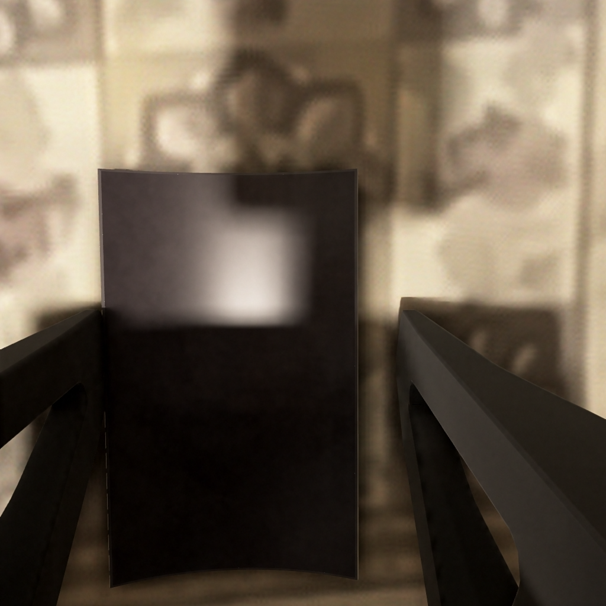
Tell me if the black curved sheet near x=257, y=443 is beyond 230 mm from the camera. Yes or no?
=> No.
the depth at the spot at pixel x=101, y=164? Use a full sentence.
=> In camera coordinates, the spot at pixel x=101, y=164 has a depth of 119 mm.
What's the camera's distance to the spot at pixel x=442, y=90? Use a full sentence.
=> In this image, the depth of the spot at pixel x=442, y=90 is roughly 120 mm.
What is the depth value of the spot at pixel x=411, y=145? Use a full sentence.
=> By my estimate, the spot at pixel x=411, y=145 is 121 mm from the camera.
Need depth of the spot at pixel x=140, y=578 from the camera. Use a full sentence.
=> The spot at pixel x=140, y=578 is at a depth of 120 mm.
how far away is the spot at pixel x=56, y=29 from the camera in this shot
Use a full sentence.
=> Seen from the camera, the spot at pixel x=56, y=29 lies at a depth of 116 mm.
